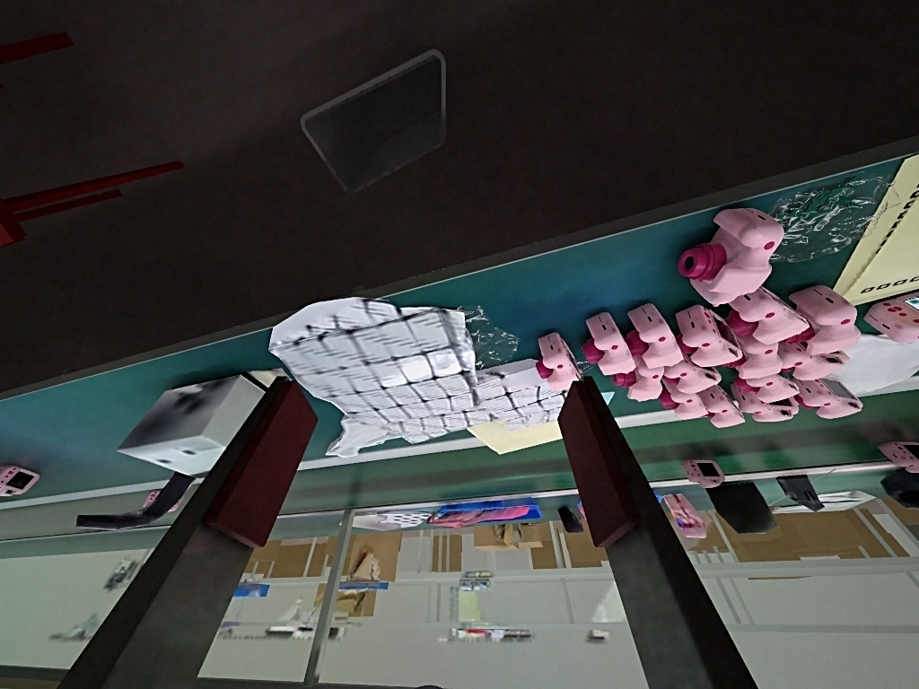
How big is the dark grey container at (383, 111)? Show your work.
True span: about 27.6 cm
Edge pixels: (321, 157), (445, 93)
Span in the image = sqrt((445 - 321)^2 + (157 - 93)^2) = 140 px
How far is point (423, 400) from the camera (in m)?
0.455
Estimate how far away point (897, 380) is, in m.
0.466
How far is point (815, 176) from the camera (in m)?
0.253
